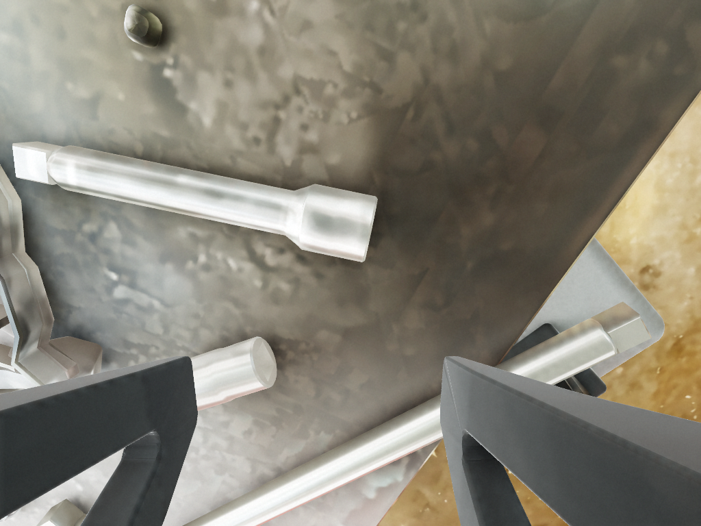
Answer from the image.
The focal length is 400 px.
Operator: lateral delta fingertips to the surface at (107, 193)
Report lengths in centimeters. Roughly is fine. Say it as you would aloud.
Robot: eight centimetres left
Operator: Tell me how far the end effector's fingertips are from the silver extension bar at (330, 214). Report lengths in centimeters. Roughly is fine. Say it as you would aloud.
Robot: seven centimetres
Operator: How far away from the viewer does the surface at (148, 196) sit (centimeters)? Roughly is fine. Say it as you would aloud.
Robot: fourteen centimetres
